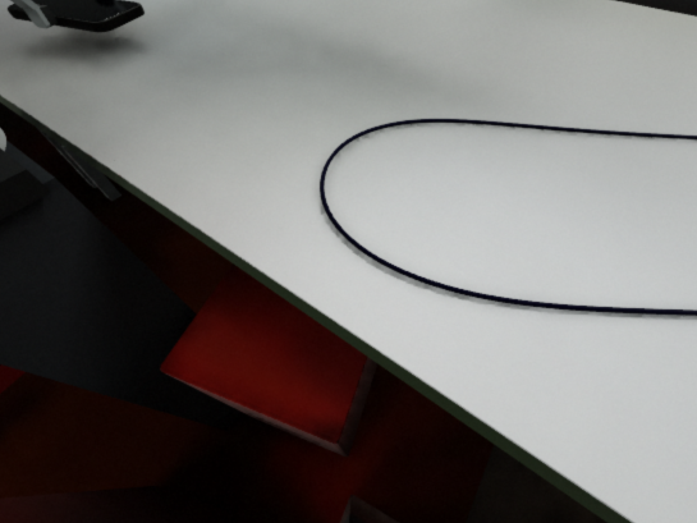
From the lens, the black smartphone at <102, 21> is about 341 mm away.
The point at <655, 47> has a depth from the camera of 382 mm.
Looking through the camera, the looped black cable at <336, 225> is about 221 mm away.
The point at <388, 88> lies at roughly 331 mm from the camera.
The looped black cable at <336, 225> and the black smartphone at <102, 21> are 373 mm apart.
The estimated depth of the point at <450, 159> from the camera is 265 mm.
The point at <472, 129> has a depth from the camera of 288 mm.
